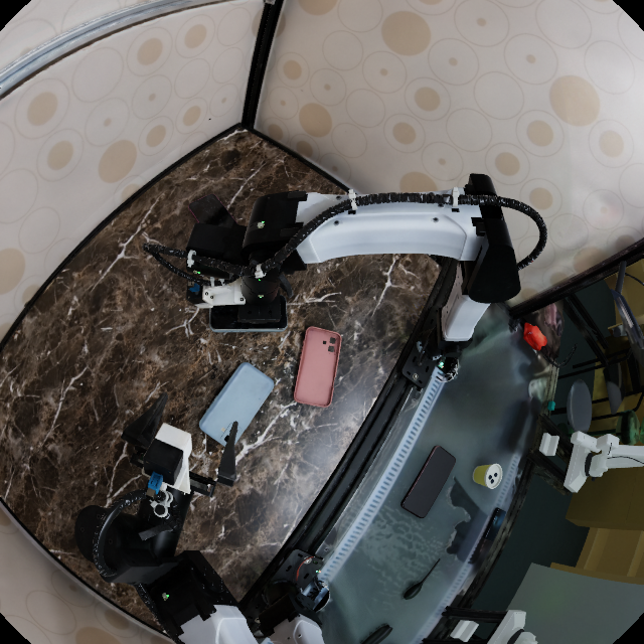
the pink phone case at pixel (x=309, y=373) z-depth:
56 cm.
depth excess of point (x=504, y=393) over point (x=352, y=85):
15 cm.
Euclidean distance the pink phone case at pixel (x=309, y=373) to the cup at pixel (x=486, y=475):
47 cm.
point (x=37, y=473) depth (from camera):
34 cm.
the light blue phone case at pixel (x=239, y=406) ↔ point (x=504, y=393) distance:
67 cm.
